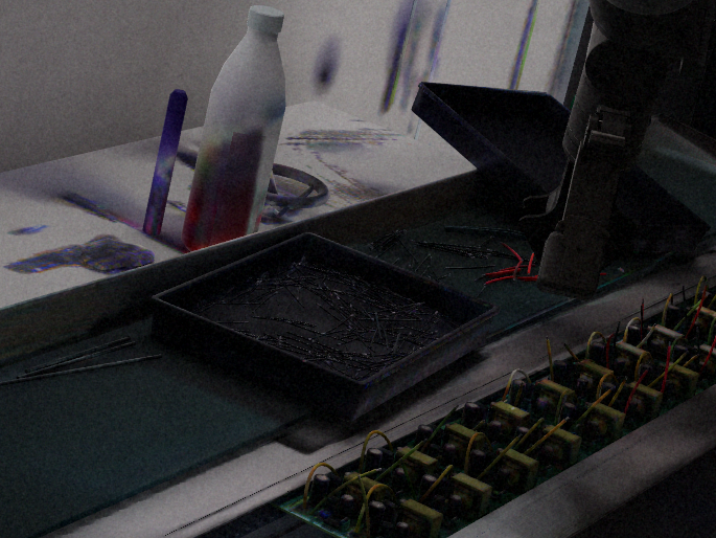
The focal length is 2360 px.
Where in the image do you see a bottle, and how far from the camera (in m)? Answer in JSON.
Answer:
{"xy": [238, 155], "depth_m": 1.987}

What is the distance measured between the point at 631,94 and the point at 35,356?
459 mm

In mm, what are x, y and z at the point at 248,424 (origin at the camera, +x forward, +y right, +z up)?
(1521, -71, -100)

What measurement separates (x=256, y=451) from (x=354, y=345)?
18.3 centimetres

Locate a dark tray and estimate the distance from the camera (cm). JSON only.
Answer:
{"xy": [478, 314], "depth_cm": 175.1}

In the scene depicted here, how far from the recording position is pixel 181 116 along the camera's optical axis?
6.618ft

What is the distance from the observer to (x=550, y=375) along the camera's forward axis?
1.73m

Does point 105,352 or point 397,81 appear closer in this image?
point 105,352

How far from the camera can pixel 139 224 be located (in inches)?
81.51

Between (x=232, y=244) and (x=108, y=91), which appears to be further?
(x=108, y=91)

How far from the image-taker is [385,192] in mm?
2316

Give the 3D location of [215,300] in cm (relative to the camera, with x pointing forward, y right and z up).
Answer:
(168.9, -10.2, -2.3)

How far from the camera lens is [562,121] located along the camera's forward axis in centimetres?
220.2

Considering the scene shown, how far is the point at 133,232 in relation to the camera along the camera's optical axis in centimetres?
204.7

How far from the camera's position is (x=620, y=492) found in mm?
1579

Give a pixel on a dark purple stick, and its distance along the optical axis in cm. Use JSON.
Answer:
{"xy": [176, 107], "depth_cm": 201.2}

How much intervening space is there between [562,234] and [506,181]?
0.34 metres

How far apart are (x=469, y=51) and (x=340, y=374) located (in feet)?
4.43

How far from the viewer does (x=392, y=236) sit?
1.92 metres

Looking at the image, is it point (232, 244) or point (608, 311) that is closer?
point (232, 244)
